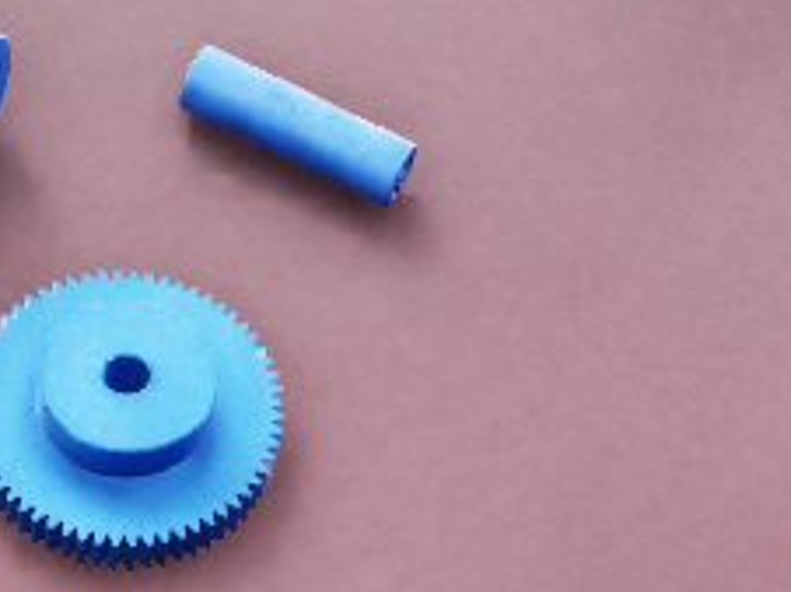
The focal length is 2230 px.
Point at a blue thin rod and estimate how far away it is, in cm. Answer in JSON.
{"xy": [313, 148], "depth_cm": 46.6}
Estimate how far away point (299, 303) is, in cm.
46.2
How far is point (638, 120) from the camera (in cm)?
49.8
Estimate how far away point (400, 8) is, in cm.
50.2
